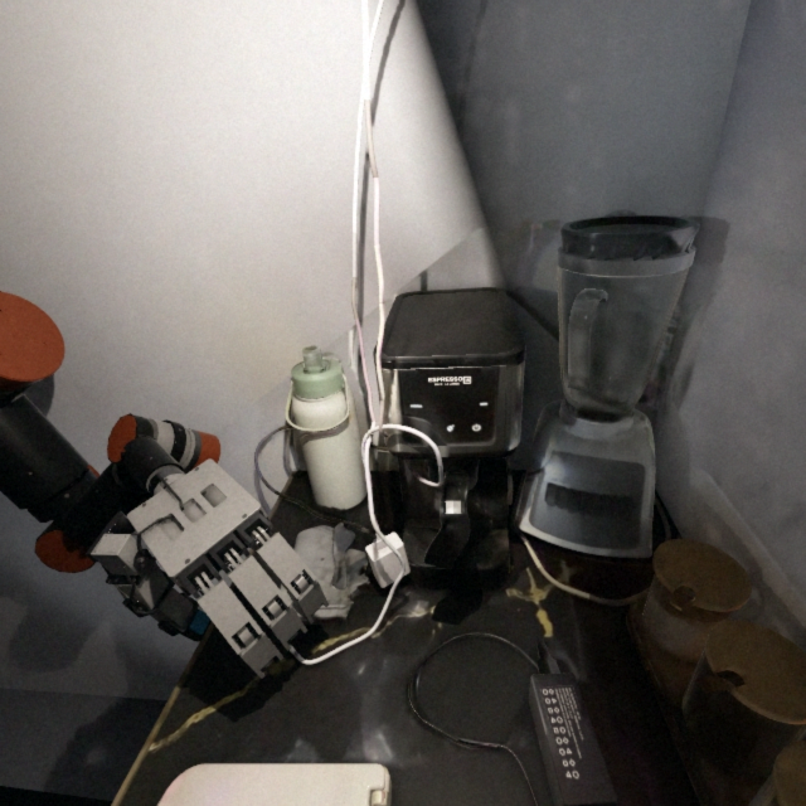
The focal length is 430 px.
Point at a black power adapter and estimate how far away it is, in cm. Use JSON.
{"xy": [581, 773], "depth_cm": 35.8}
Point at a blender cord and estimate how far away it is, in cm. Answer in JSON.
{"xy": [644, 593], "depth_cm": 51.5}
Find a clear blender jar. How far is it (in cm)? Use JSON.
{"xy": [598, 343], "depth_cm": 47.5}
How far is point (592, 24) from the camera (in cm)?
46.8
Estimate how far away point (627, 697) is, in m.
0.444
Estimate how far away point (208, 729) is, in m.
0.450
